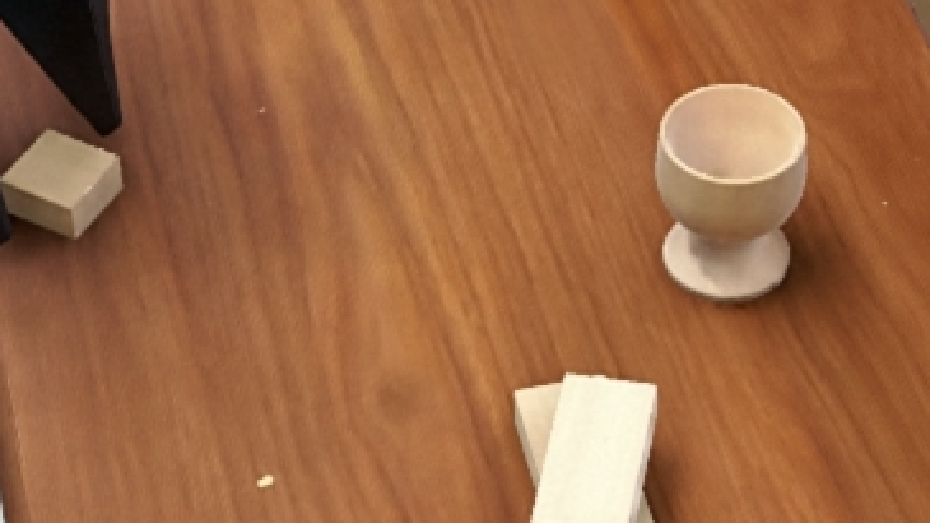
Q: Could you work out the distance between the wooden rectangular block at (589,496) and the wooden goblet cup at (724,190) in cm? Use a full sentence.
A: The segment joining the wooden rectangular block at (589,496) and the wooden goblet cup at (724,190) has a length of 11.4 centimeters.
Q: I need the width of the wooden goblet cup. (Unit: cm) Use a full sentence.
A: Measured across, the wooden goblet cup comes to 4.5 centimeters.
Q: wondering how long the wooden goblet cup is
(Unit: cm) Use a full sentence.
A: Tip to tip, the wooden goblet cup measures about 7.1 centimeters.
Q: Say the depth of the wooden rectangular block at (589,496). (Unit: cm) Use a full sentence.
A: From the lens, the wooden rectangular block at (589,496) is about 94.4 centimeters away.
